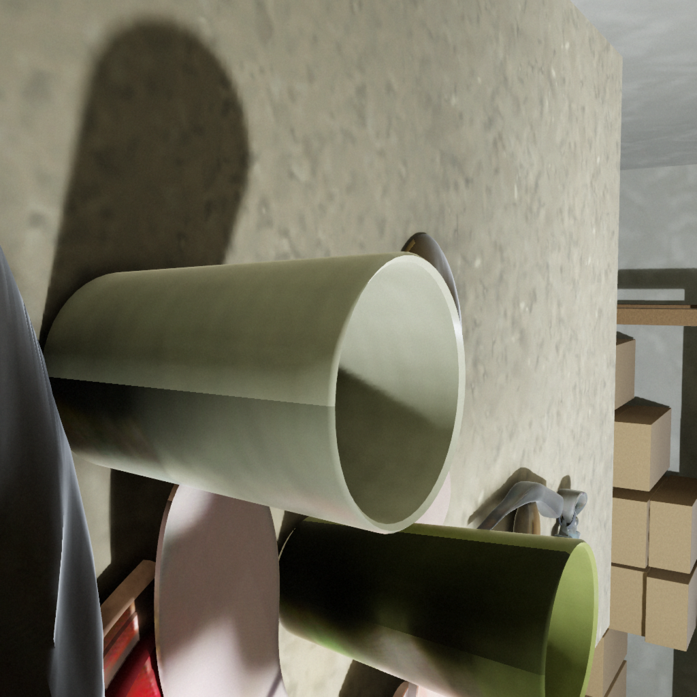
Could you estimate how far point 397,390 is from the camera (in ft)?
0.79

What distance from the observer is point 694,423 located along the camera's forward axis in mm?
2106

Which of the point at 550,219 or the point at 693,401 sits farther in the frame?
the point at 693,401

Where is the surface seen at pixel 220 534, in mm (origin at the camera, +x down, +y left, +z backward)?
(66, 45, -268)

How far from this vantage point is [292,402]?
0.572 feet

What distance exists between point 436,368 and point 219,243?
0.11m

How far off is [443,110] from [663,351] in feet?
6.14

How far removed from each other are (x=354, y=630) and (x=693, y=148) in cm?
180.3

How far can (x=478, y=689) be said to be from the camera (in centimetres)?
27.7

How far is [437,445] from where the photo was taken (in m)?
0.23

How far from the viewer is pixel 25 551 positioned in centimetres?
19.2

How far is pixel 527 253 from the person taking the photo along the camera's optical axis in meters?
0.60

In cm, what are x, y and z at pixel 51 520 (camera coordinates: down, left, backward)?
(4.6, 7.9, -20.2)

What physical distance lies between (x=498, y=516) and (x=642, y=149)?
1534 mm

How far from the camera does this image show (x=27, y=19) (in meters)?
0.22

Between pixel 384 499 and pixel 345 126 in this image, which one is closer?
pixel 384 499

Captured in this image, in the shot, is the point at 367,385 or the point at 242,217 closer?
the point at 367,385

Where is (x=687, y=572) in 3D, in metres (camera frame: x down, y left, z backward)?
(0.548, -0.831, -1.851)

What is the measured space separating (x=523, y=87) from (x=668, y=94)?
840 millimetres

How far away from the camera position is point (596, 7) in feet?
2.84

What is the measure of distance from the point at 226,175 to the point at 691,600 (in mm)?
1965

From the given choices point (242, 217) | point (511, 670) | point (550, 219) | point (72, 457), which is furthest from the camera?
point (550, 219)

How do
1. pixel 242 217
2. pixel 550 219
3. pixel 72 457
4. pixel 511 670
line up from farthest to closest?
1. pixel 550 219
2. pixel 242 217
3. pixel 511 670
4. pixel 72 457
